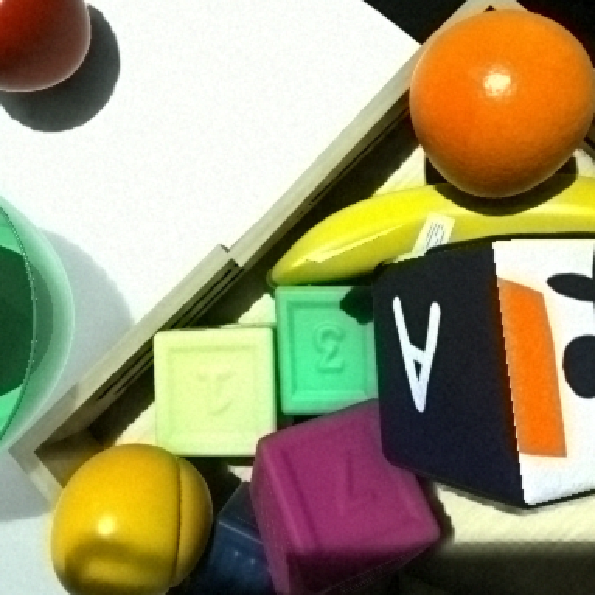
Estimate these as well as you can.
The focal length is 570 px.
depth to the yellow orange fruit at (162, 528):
221 mm
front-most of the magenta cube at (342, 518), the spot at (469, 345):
The spot at (469, 345)
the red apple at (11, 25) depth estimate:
251 mm
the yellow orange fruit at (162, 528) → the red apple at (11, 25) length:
225 mm
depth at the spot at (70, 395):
263 mm
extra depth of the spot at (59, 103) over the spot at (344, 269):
63 mm
